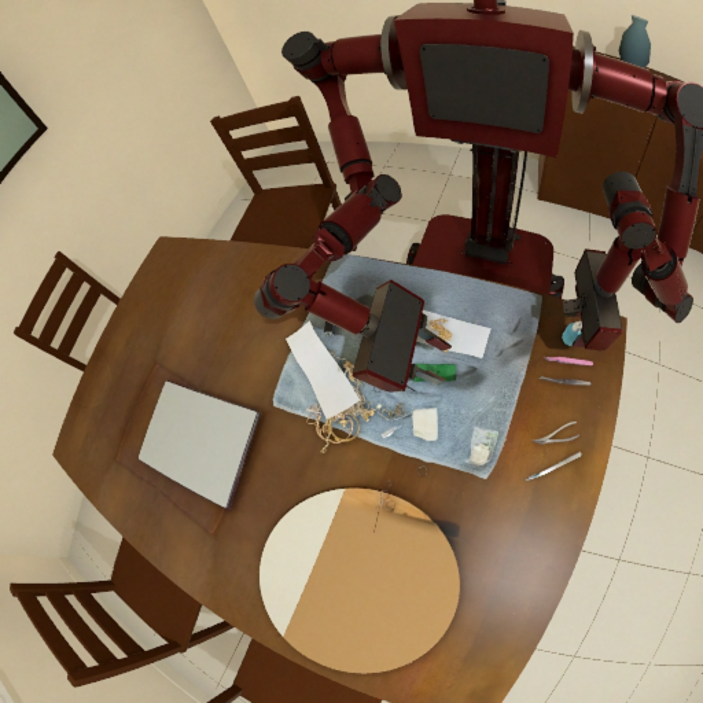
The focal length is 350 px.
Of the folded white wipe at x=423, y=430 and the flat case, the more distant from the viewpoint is the flat case.
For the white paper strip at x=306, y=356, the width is 68mm.
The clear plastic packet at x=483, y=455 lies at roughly 571mm from the camera.
